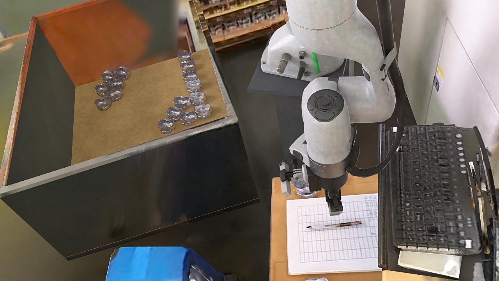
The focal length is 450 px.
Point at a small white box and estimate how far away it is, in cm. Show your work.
Location: (418, 263)
Edges: (427, 273), (430, 253)
Apparent size = sqrt((430 - 427)**2 + (273 - 253)**2) = 20 px
Real size ~ 3.9 cm
Depth = focal length * real size / apparent size = 450 * 3.9 / 20 = 87.8 cm
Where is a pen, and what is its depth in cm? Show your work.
Location: (330, 225)
Edges: (307, 228), (361, 222)
Apparent size = sqrt((361 - 307)**2 + (228 - 222)**2) = 54 px
Real size ~ 13.6 cm
Depth = focal length * real size / apparent size = 450 * 13.6 / 54 = 113.3 cm
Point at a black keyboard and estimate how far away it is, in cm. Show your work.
Location: (438, 217)
Edges: (390, 193), (471, 189)
Apparent size = sqrt((471 - 390)**2 + (193 - 189)**2) = 81 px
Real size ~ 16.0 cm
Depth = focal length * real size / apparent size = 450 * 16.0 / 81 = 88.9 cm
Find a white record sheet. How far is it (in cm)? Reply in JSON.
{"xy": [342, 272], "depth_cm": 105.6}
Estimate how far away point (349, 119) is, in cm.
83.7
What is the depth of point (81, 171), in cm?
142.1
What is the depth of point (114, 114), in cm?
226.8
